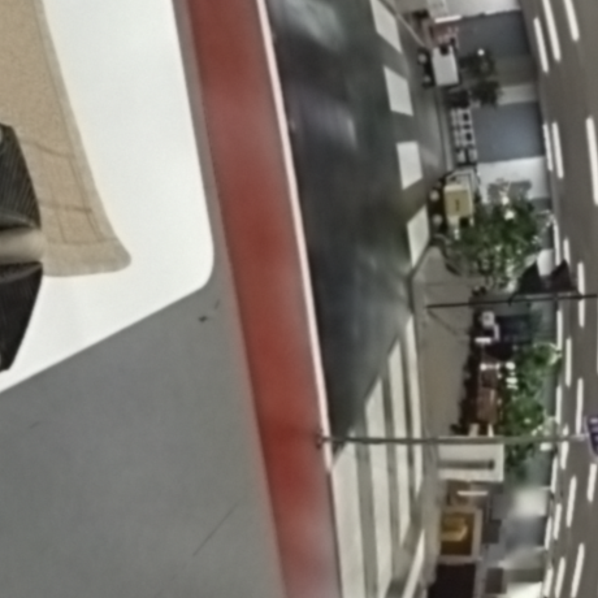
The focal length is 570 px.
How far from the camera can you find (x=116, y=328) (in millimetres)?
417

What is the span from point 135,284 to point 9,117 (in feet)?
0.739

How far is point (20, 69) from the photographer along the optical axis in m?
0.251

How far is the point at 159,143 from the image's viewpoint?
480mm

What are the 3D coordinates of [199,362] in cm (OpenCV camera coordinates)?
(-35.9, 23.2, 205.2)

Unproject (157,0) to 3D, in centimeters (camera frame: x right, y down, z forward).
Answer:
(-13.0, -28.5, 48.1)

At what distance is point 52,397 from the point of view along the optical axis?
4.421ft

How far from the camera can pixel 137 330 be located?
1.706 meters

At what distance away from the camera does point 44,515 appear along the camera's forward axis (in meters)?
1.283

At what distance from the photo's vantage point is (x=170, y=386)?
1868 millimetres

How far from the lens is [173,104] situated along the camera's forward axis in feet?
1.651

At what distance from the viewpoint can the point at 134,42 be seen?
44.6 centimetres

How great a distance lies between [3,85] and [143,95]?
0.239 metres

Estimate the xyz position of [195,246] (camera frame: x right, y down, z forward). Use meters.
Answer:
(-0.098, -0.050, 0.532)

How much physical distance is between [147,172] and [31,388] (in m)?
1.027
